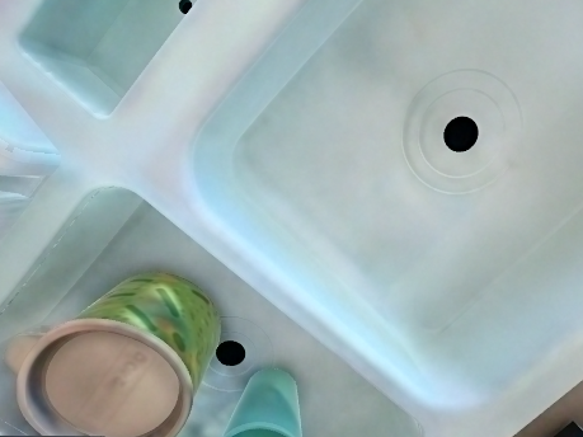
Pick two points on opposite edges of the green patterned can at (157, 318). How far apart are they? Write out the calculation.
True size ≈ 5.6 cm
Endpoints: (112, 289), (214, 354)
Size in the image = sqrt((214 - 112)^2 + (354 - 289)^2) = 121 px
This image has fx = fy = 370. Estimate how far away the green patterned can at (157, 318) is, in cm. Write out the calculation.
Depth = focal length * true size / size in the image = 370 * 5.6 / 121 = 17.1 cm
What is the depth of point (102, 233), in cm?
17.0
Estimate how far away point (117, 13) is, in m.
0.146
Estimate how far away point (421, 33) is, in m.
0.177
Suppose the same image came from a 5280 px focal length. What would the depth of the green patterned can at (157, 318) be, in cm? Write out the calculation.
Depth = focal length * true size / size in the image = 5280 * 5.6 / 121 = 244.4 cm
